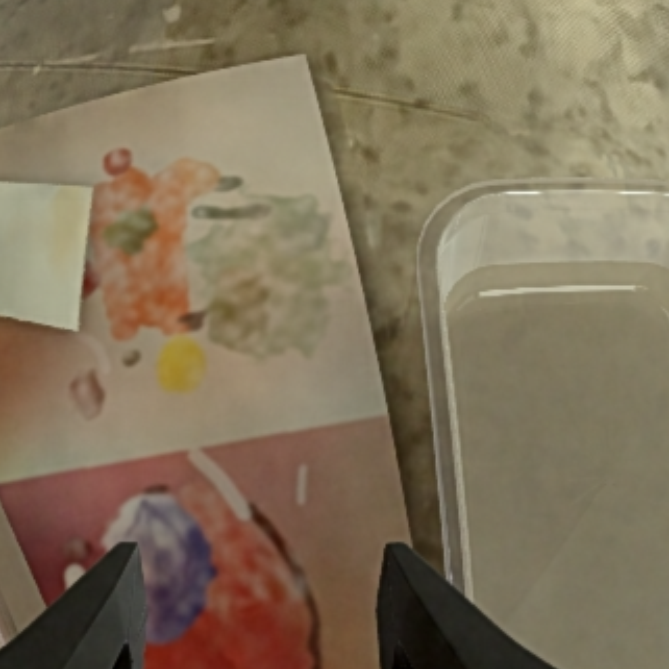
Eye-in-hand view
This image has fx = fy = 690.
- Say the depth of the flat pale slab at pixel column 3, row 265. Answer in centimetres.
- 23.2 cm, roughly.
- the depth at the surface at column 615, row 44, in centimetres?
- The surface at column 615, row 44 sits about 26.7 cm away.
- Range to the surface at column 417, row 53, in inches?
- Depth: 10.4 in.
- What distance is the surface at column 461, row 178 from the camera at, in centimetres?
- Somewhere near 24.2 cm.
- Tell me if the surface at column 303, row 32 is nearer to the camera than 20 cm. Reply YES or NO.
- NO
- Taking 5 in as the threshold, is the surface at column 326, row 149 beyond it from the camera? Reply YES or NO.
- YES
